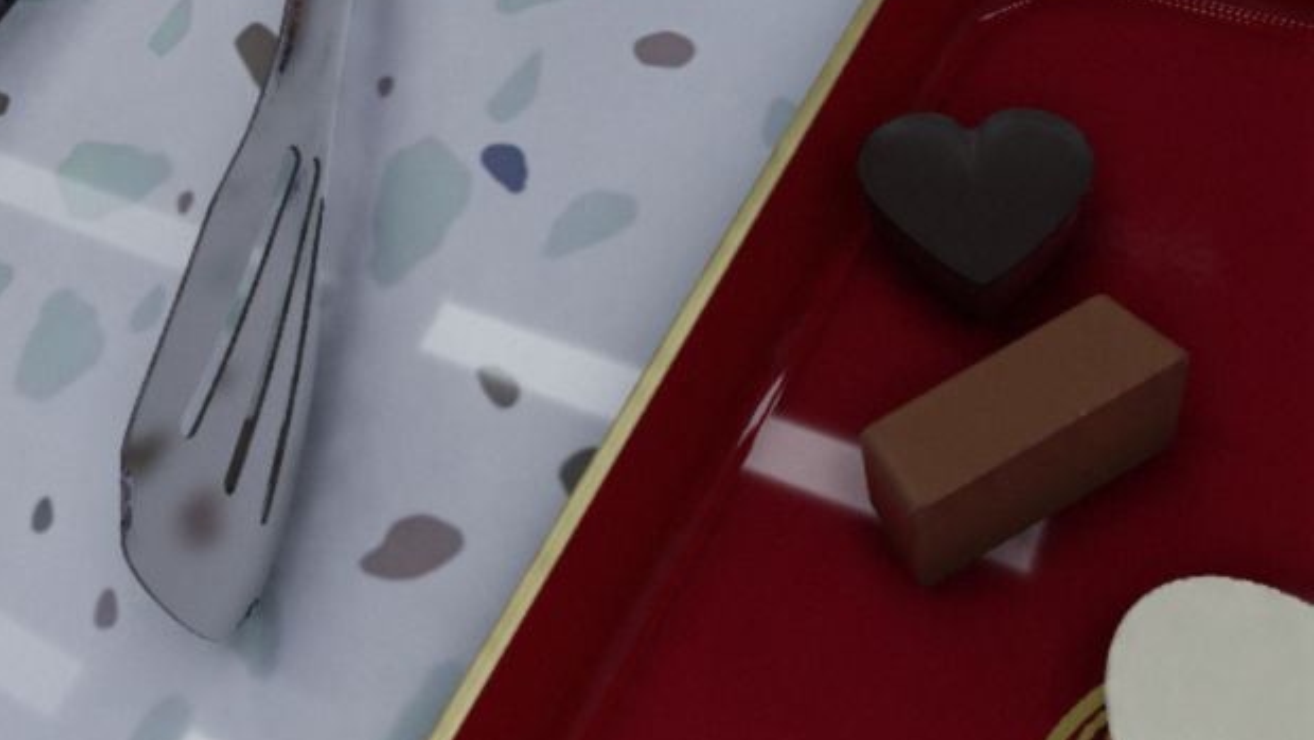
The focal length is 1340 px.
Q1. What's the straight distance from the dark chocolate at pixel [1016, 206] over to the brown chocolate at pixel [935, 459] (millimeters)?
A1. 40 mm

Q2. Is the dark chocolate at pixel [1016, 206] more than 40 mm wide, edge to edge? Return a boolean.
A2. false

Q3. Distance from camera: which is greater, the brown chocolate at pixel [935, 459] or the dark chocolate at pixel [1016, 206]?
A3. the dark chocolate

